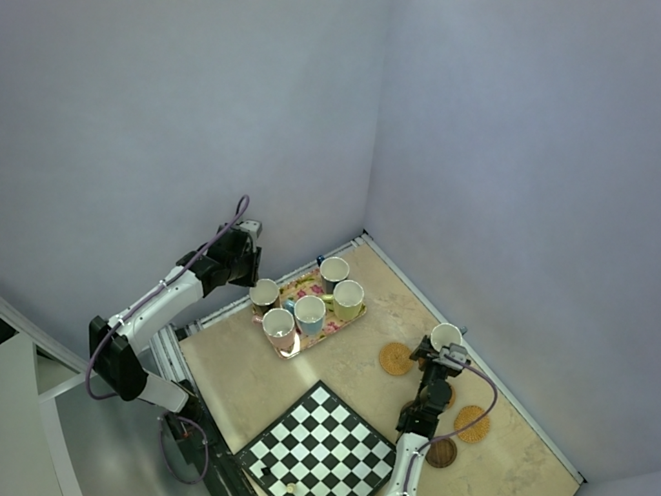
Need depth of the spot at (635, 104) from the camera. About 29.3 cm.
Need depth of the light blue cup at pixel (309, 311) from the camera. About 93.2 cm.
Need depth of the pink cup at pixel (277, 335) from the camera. About 90.9 cm.
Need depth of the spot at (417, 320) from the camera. About 95.6 cm.
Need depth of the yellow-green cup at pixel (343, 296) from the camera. About 95.9 cm.
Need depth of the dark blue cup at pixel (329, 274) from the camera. About 100.4 cm.
